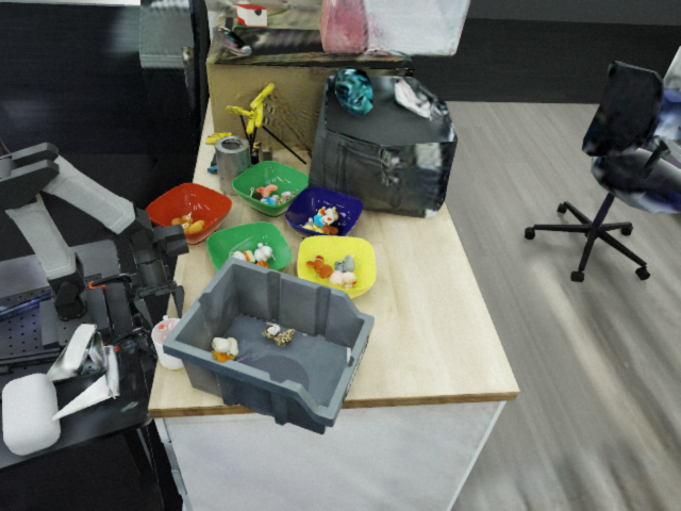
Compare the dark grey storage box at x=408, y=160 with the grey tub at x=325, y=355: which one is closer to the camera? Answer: grey tub
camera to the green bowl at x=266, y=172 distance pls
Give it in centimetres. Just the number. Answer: 165
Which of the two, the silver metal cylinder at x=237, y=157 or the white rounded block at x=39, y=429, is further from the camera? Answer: silver metal cylinder
